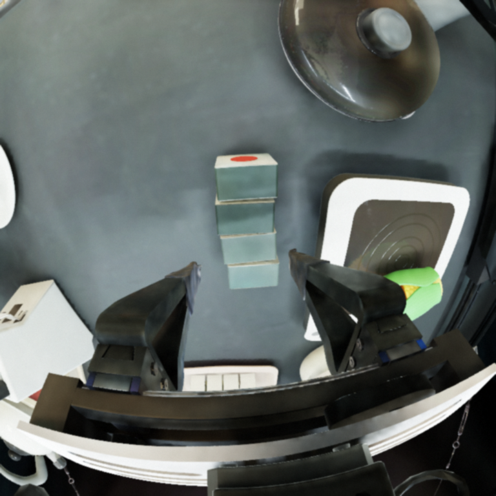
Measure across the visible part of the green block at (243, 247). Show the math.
Actual size ≈ 3.6 cm
Endpoints: (222, 251), (276, 243)
Size in pixels = √((276 − 222)² + (251 − 243)²) = 55 px
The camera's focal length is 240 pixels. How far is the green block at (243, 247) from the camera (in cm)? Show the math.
Depth = focal length × actual size ÷ size in pixels = 240 × 3.6 ÷ 55 = 15.7 cm
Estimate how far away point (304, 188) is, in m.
0.177
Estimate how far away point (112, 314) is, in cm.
7.2
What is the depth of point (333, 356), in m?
0.101
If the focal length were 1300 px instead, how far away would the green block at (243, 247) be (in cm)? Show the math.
Depth = focal length × actual size ÷ size in pixels = 1300 × 3.6 ÷ 55 = 85.1 cm
